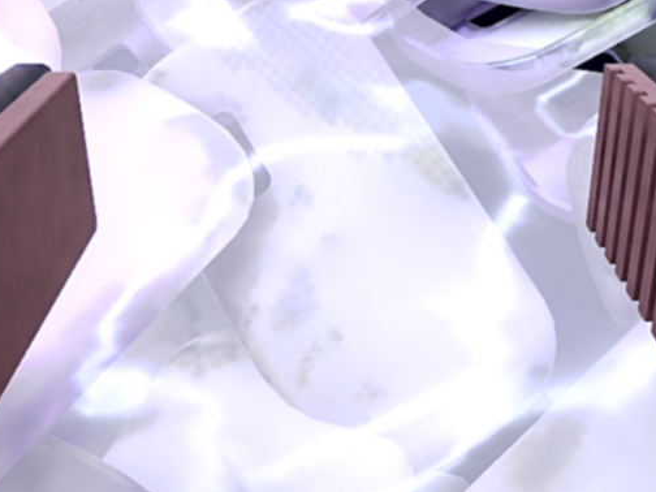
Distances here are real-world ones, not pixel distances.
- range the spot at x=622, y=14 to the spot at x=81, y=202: 4.1 in
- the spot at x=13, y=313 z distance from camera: 3.1 in
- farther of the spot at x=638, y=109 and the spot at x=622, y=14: the spot at x=622, y=14
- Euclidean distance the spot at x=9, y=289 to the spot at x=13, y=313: 0.1 in
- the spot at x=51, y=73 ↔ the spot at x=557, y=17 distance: 4.3 in
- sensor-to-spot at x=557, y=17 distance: 6.8 in
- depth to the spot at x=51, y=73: 3.8 in
